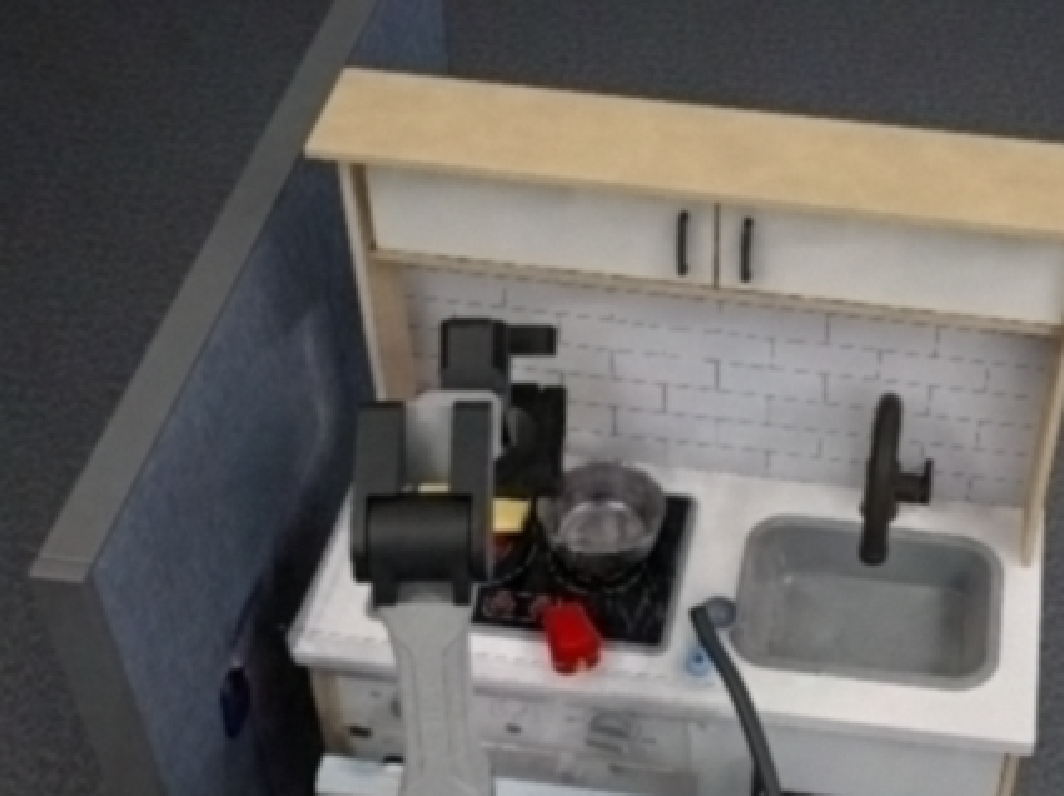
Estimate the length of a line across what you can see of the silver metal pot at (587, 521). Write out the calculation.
True size ≈ 11.9 cm
Edge pixels: (563, 562), (642, 468)
Size in pixels = √((642 - 563)² + (562 - 468)²) = 123 px
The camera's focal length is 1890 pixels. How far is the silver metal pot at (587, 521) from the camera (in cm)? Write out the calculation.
Depth = focal length · true size / size in pixels = 1890 · 11.9 / 123 = 182.9 cm
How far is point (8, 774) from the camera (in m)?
2.328
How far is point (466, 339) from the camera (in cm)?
156.5
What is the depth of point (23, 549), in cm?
258.2
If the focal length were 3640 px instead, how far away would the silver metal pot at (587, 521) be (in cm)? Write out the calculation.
Depth = focal length · true size / size in pixels = 3640 · 11.9 / 123 = 352.2 cm
